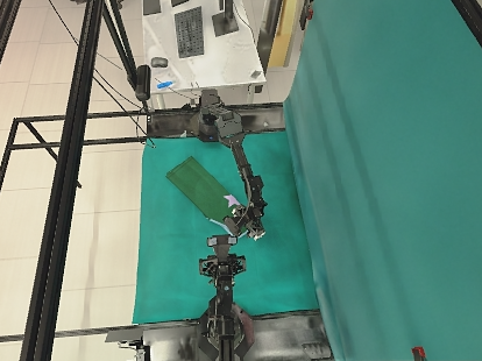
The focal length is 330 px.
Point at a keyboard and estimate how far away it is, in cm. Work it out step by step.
Position in the image: (195, 36)
Edges: (175, 33), (202, 30)
Size in pixels = √((202 − 175)² + (33 − 30)²) = 27 px
Physical size ≈ 16.2 cm
Distance = focal length × physical size / size in pixels = 330 × 16.2 / 27 = 198.0 cm
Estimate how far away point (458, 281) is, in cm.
58.6
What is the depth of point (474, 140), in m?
0.53
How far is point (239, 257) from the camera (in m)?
1.06
